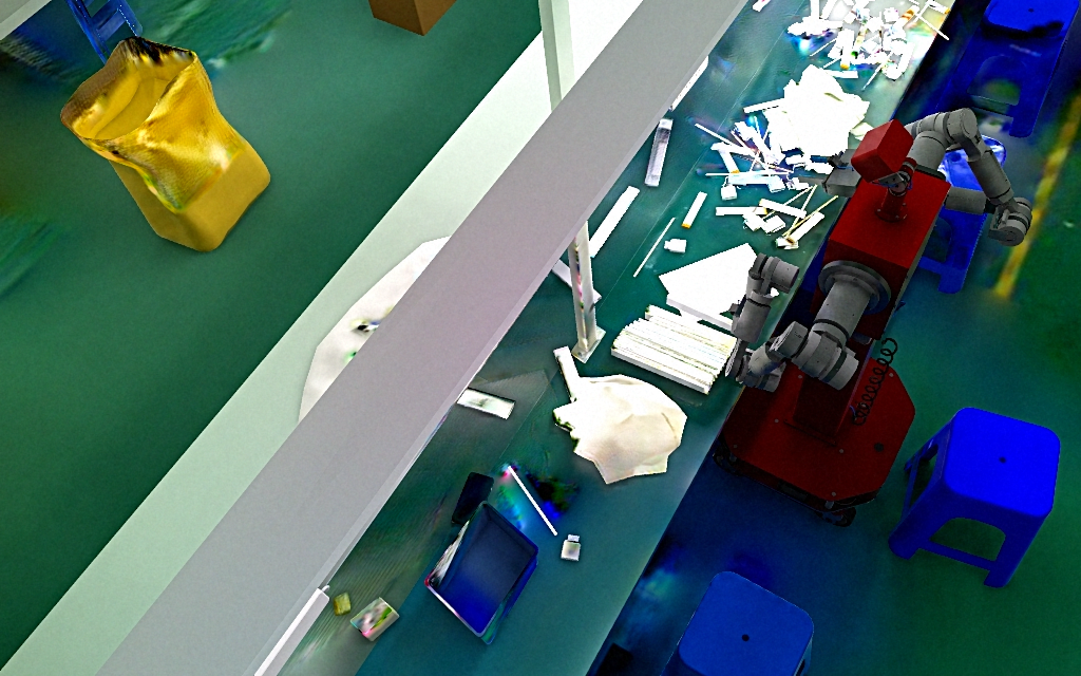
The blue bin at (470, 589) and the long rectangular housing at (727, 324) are 3.1 feet apart.
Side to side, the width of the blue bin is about 0.6 feet.
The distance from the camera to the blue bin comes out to 6.9 feet.
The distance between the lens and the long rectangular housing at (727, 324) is 7.7 feet.
